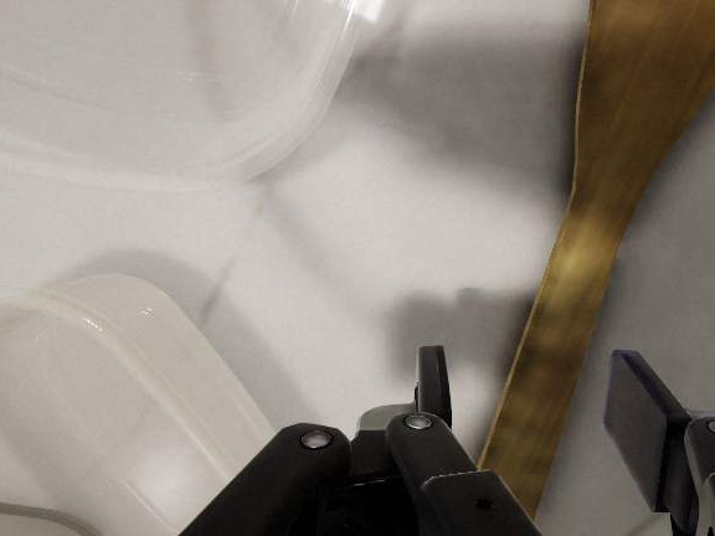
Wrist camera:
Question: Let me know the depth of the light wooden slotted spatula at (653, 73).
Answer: about 19.1 cm

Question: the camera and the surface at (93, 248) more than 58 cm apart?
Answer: no

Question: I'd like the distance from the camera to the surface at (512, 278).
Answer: about 22.7 cm

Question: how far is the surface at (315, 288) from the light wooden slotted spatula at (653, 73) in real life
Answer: about 13.0 cm

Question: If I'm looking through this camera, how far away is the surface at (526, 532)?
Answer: about 8.4 cm

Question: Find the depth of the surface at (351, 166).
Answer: about 22.1 cm

